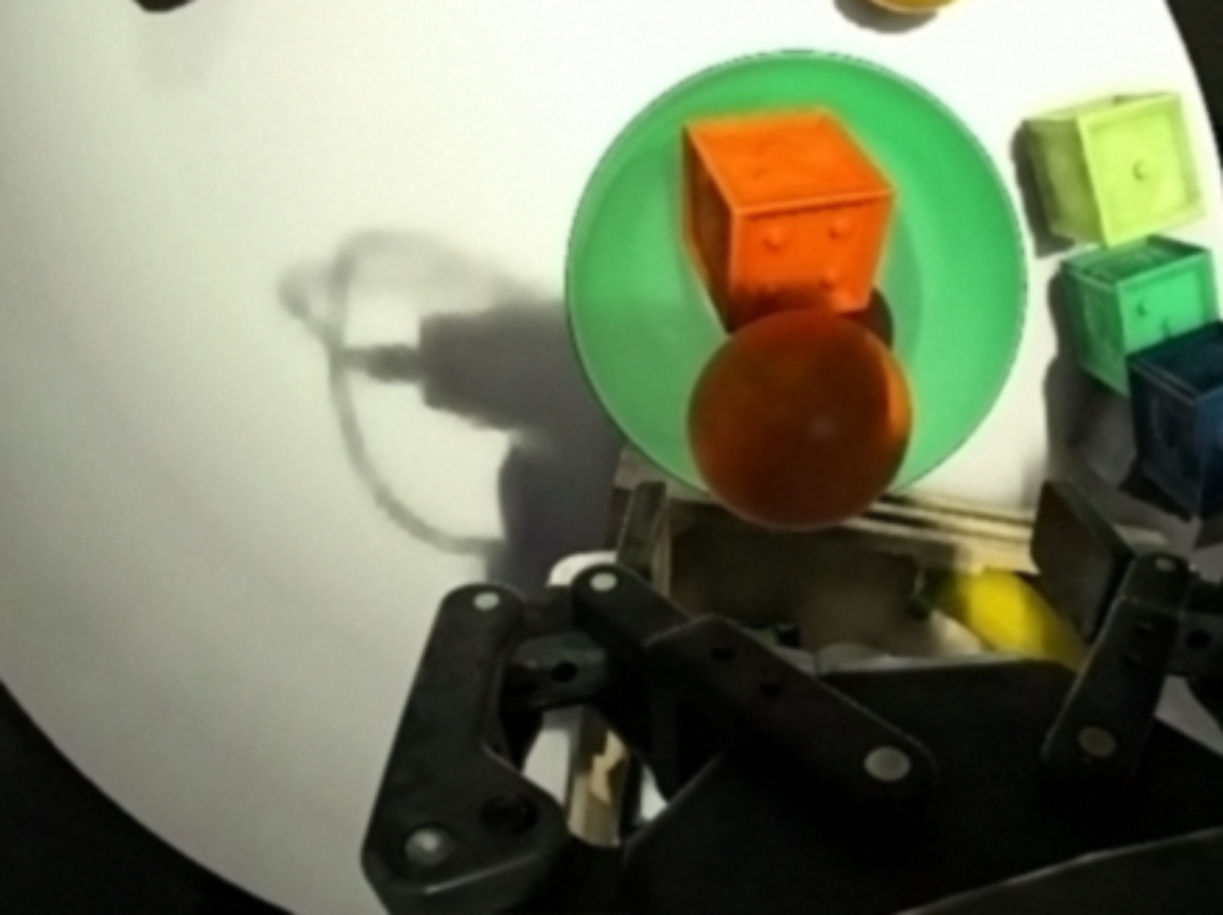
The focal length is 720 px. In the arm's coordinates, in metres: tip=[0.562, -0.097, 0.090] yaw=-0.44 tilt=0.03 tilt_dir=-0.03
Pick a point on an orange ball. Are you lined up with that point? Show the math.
Orange ball: pixel (768, 446)
Going straight down, the gripper lands at: (830, 442)
Offset right in the picture ≈ -0.018 m
Offset up in the picture ≈ -0.003 m
Picture right, in the arm's axes = (cos(yaw), sin(yaw)) = (cos(-0.44), sin(-0.44)) = (0.905, -0.426)
Picture up, in the arm's axes = (-sin(yaw), cos(yaw)) = (0.426, 0.905)
Move = offset right × picture right + offset up × picture up = -0.018 × (0.905, -0.426) + (-0.003) × (0.426, 0.905) = (-0.018, 0.005) m
Target = tip + move = (0.562, -0.097) + (-0.018, 0.005) = (0.544, -0.092) m
Length of the move = √((-0.018)² + 0.005²) = 0.019 m
Lined up (within 0.02 m)? 0.019 < 0.02, so yes
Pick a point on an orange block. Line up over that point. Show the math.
Orange block: pixel (818, 200)
Going straight down, the gripper lands at: (830, 442)
Offset right in the picture ≈ 0.000 m
Offset up in the picture ≈ 0.064 m
Picture right, in the arm's axes = (cos(yaw), sin(yaw)) = (cos(-0.44), sin(-0.44)) = (0.905, -0.426)
Picture up, in the arm's axes = (-sin(yaw), cos(yaw)) = (0.426, 0.905)
Move = offset right × picture right + offset up × picture up = 0.000 × (0.905, -0.426) + 0.064 × (0.426, 0.905) = (0.027, 0.058) m
Target = tip + move = (0.562, -0.097) + (0.027, 0.058) = (0.589, -0.039) m
Length of the move = √(0.027² + 0.058²) = 0.064 m
Lined up before moving (within 0.02 m)? 0.064 ≥ 0.02, so no
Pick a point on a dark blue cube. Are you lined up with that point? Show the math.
Dark blue cube: pixel (1190, 412)
Going straight down, the gripper lands at: (830, 442)
Offset right in the picture ≈ 0.144 m
Offset up in the picture ≈ -0.002 m
Picture right, in the arm's axes = (cos(yaw), sin(yaw)) = (cos(-0.44), sin(-0.44)) = (0.905, -0.426)
Picture up, in the arm's axes = (-sin(yaw), cos(yaw)) = (0.426, 0.905)
Move = offset right × picture right + offset up × picture up = 0.144 × (0.905, -0.426) + (-0.002) × (0.426, 0.905) = (0.129, -0.063) m
Target = tip + move = (0.562, -0.097) + (0.129, -0.063) = (0.691, -0.160) m
Length of the move = √(0.129² + (-0.063)²) = 0.144 m
Lined up (within 0.02 m)? 0.144 ≥ 0.02, so no
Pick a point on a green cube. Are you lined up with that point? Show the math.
Green cube: pixel (1109, 300)
Going straight down, the gripper lands at: (830, 442)
Offset right in the picture ≈ 0.136 m
Offset up in the picture ≈ 0.026 m
Picture right, in the arm's axes = (cos(yaw), sin(yaw)) = (cos(-0.44), sin(-0.44)) = (0.905, -0.426)
Picture up, in the arm's axes = (-sin(yaw), cos(yaw)) = (0.426, 0.905)
Move = offset right × picture right + offset up × picture up = 0.136 × (0.905, -0.426) + 0.026 × (0.426, 0.905) = (0.134, -0.034) m
Target = tip + move = (0.562, -0.097) + (0.134, -0.034) = (0.696, -0.131) m
Length of the move = √(0.134² + (-0.034)²) = 0.138 m
Lined up (within 0.02 m)? 0.138 ≥ 0.02, so no
